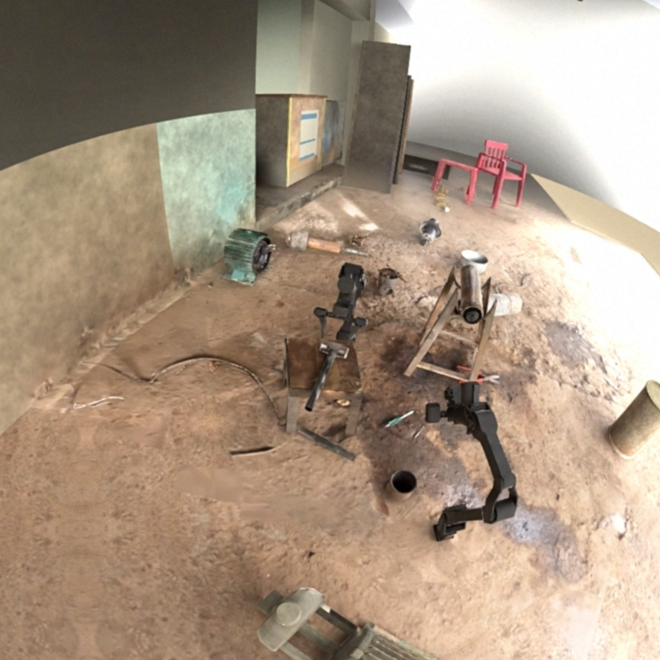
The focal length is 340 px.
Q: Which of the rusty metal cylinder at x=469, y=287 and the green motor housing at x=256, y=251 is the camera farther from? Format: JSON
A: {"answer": "green motor housing"}
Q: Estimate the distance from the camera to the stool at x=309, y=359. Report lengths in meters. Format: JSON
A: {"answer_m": 1.22}
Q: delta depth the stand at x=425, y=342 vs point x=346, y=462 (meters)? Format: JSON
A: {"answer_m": 0.25}
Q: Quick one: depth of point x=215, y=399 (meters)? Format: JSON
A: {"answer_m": 1.36}
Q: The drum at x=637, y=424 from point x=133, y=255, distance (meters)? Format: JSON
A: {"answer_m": 2.64}
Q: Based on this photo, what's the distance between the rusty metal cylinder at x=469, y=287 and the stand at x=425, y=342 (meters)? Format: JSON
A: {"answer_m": 0.31}
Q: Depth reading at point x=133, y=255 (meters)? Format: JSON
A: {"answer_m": 1.52}
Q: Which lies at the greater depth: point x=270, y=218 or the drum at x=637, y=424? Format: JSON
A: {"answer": "point x=270, y=218"}
